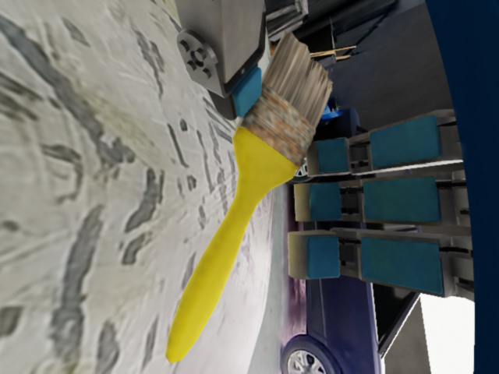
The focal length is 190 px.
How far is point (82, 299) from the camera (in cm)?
13.6
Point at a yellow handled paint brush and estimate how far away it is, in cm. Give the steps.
Location: (263, 132)
Opposite edges: (176, 362), (309, 51)
Span in pixels = sqrt((309 - 176)^2 + (362 - 51)^2) = 338 px
True span: about 20.3 cm
Distance = focal length * true span / span in pixels = 190 * 20.3 / 338 = 11.4 cm
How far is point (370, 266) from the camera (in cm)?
10.4
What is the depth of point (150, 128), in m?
0.187
